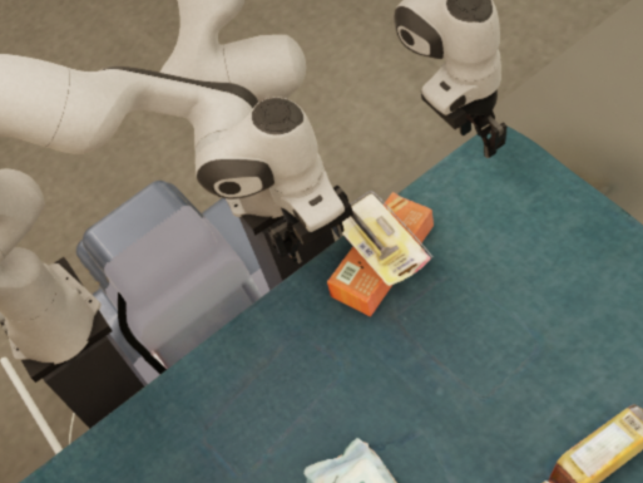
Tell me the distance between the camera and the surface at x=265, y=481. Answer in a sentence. The camera sees the surface at x=265, y=481 at a depth of 5.3 ft.
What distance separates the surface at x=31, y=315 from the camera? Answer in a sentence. The camera is separated from the surface at x=31, y=315 by 5.5 ft.
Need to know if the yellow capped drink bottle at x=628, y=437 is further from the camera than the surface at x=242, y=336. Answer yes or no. No.
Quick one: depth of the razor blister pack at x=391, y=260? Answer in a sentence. In this image, the depth of the razor blister pack at x=391, y=260 is roughly 5.6 ft.
